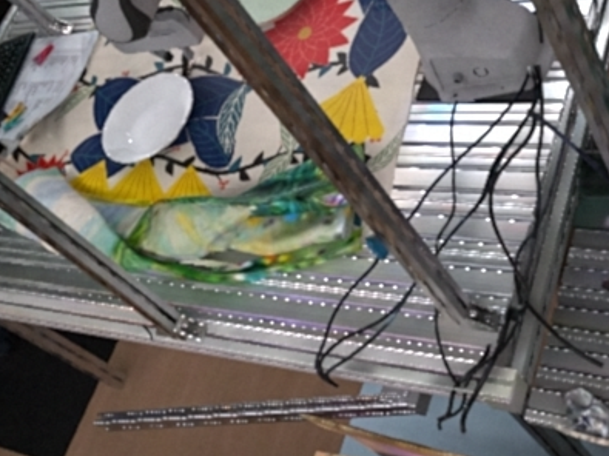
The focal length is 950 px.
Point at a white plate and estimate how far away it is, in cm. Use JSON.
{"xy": [127, 134], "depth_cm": 181.6}
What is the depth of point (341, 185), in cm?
100.7
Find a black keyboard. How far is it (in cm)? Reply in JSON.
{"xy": [8, 59], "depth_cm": 213.6}
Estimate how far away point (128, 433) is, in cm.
242.6
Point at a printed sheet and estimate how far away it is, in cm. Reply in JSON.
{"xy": [33, 96], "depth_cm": 203.9}
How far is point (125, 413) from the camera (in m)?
1.536
